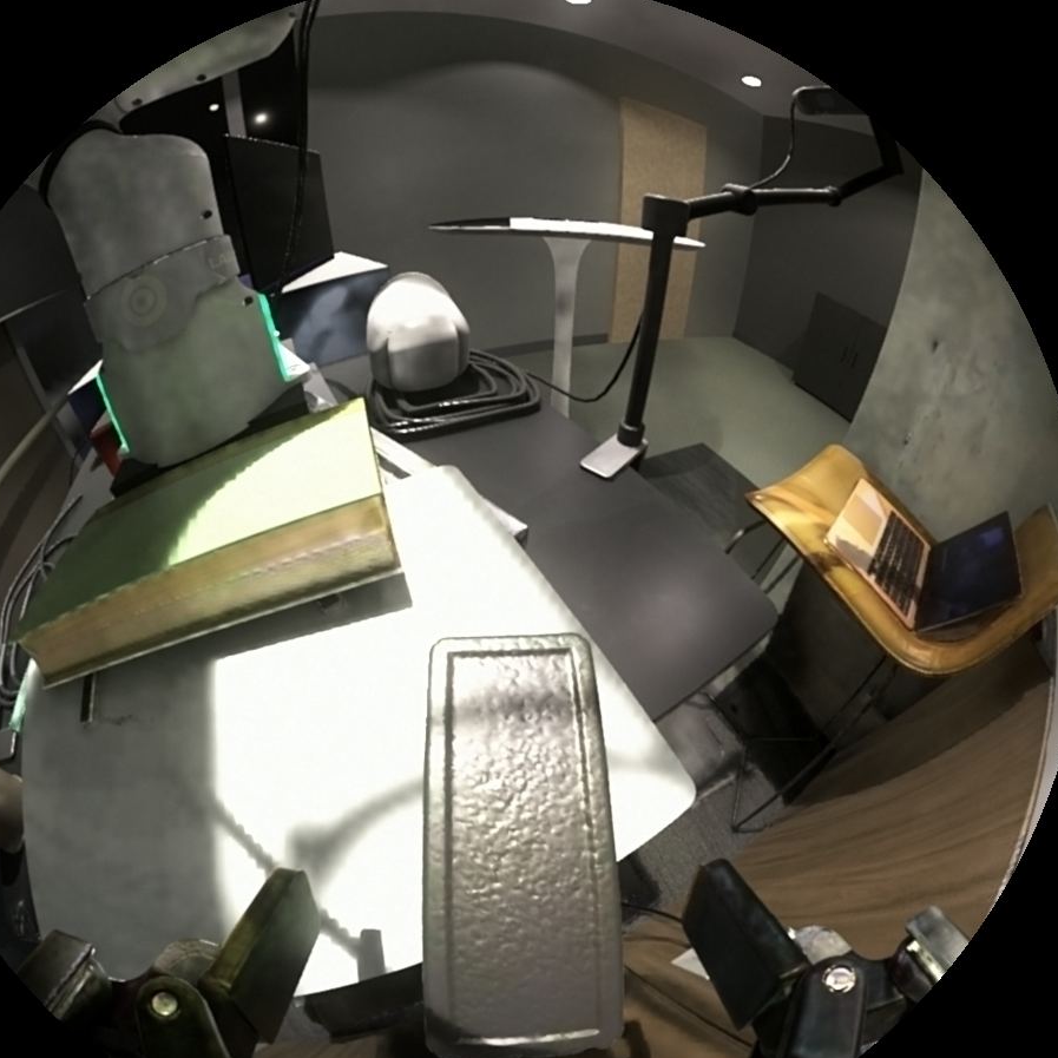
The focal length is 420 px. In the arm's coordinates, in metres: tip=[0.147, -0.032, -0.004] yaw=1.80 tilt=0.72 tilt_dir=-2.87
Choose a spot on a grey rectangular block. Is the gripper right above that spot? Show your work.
Grey rectangular block: at (510, 766)
Spot straight below the gripper: (499, 875)
Gap right in the picture ≈ 0.004 m
Gap up in the picture ≈ 0.029 m
Picture right, in the arm's axes = (cos(yaw), sin(yaw)) = (cos(1.80), sin(1.80)) = (-0.227, 0.974)
Picture up, in the arm's axes = (-sin(yaw), cos(yaw)) = (-0.974, -0.227)
Move = gap right × picture right + gap up × picture up = 0.004 × (-0.227, 0.974) + 0.029 × (-0.974, -0.227) = (-0.029, -0.003) m
Goal = tip + move = (0.147, -0.032) + (-0.029, -0.003) = (0.118, -0.035) m
Length of the move = √((-0.029)² + (-0.003)²) = 0.029 m
Lined up (within 0.02 m)? 0.029 ≥ 0.02, so no
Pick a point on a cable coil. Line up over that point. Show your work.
Cable coil: at (485, 418)
Spot straight below the gripper: (499, 875)
Gap right in the picture ≈ -0.002 m
Gap up in the picture ≈ 0.342 m
Picture right, in the arm's axes = (cos(yaw), sin(yaw)) = (cos(1.80), sin(1.80)) = (-0.227, 0.974)
Picture up, in the arm's axes = (-sin(yaw), cos(yaw)) = (-0.974, -0.227)
Move = gap right × picture right + gap up × picture up = -0.002 × (-0.227, 0.974) + 0.342 × (-0.974, -0.227) = (-0.333, -0.080) m
Goal = tip + move = (0.147, -0.032) + (-0.333, -0.080) = (-0.186, -0.112) m
Length of the move = √((-0.333)² + (-0.080)²) = 0.342 m
Lined up already (within 0.02 m)? 0.342 ≥ 0.02, so no
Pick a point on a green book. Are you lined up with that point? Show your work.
Green book: at (251, 527)
Spot straight below the gripper: (499, 875)
Gap right in the picture ≈ -0.088 m
Gap up in the picture ≈ 0.104 m
Picture right, in the arm's axes = (cos(yaw), sin(yaw)) = (cos(1.80), sin(1.80)) = (-0.227, 0.974)
Picture up, in the arm's axes = (-sin(yaw), cos(yaw)) = (-0.974, -0.227)
Move = gap right × picture right + gap up × picture up = -0.088 × (-0.227, 0.974) + 0.104 × (-0.974, -0.227) = (-0.081, -0.109) m
Goal = tip + move = (0.147, -0.032) + (-0.081, -0.109) = (0.066, -0.141) m
Length of the move = √((-0.081)² + (-0.109)²) = 0.136 m
Lined up (within 0.02 m)? 0.136 ≥ 0.02, so no
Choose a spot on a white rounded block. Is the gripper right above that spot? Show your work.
White rounded block: at (418, 355)
Spot straight below the gripper: (499, 875)
Gap right in the picture ≈ -0.063 m
Gap up in the picture ≈ 0.383 m
Picture right, in the arm's axes = (cos(yaw), sin(yaw)) = (cos(1.80), sin(1.80)) = (-0.227, 0.974)
Picture up, in the arm's axes = (-sin(yaw), cos(yaw)) = (-0.974, -0.227)
Move = gap right × picture right + gap up × picture up = -0.063 × (-0.227, 0.974) + 0.383 × (-0.974, -0.227) = (-0.359, -0.148) m
Goal = tip + move = (0.147, -0.032) + (-0.359, -0.148) = (-0.212, -0.180) m
Length of the move = √((-0.359)² + (-0.148)²) = 0.388 m
Lined up (within 0.02 m)? 0.388 ≥ 0.02, so no
